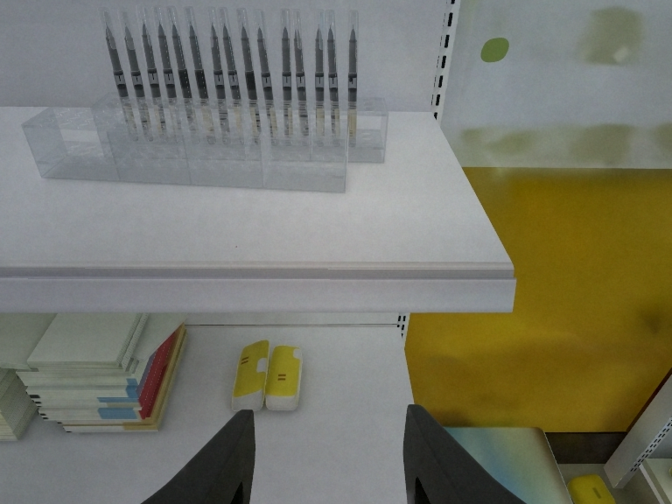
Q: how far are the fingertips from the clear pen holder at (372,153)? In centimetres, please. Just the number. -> 44.7
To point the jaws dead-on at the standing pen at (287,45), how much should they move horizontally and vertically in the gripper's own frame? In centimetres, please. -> left by 4.7; up by 8.3
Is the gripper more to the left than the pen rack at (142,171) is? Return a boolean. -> false
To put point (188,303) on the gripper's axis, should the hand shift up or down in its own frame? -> down
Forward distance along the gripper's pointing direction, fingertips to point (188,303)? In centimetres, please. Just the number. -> 23.5
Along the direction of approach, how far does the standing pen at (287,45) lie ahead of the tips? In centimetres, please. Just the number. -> 43.9
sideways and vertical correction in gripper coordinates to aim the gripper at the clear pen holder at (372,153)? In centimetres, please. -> right by 4.2; down by 2.7
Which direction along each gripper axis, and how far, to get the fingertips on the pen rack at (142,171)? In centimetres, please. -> left by 19.5; down by 3.4; forward by 39.1
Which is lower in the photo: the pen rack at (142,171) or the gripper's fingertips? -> the gripper's fingertips
